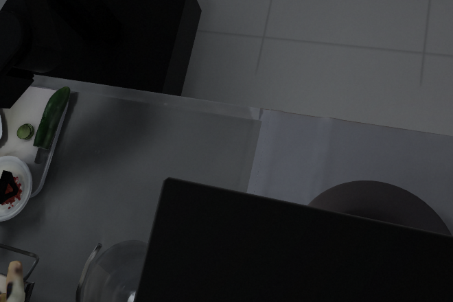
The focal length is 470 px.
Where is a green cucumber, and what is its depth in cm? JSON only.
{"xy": [51, 124], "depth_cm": 108.5}
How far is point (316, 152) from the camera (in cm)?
95.1
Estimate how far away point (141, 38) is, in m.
1.785
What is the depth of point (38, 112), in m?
1.145
